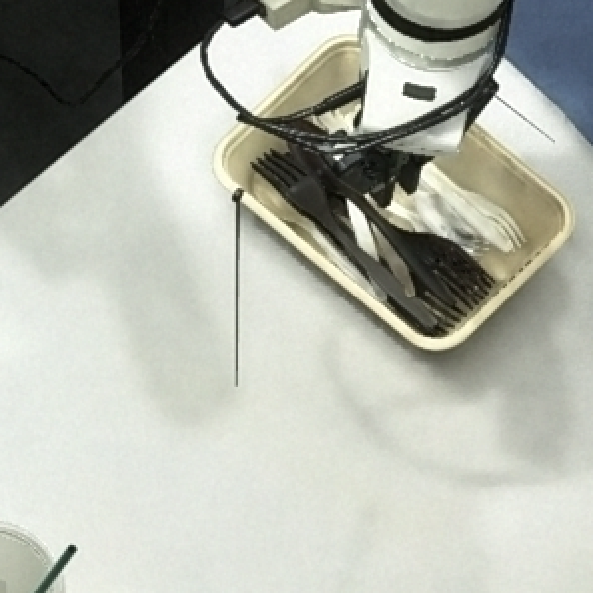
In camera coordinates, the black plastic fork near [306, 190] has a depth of 3.08 metres.
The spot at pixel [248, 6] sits 2.87 metres from the camera.
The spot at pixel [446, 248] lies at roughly 3.07 metres from the camera.
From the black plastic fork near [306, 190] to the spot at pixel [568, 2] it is 0.25 metres.
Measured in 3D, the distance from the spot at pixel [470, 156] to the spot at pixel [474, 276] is 0.09 metres.
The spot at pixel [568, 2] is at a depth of 3.18 metres.
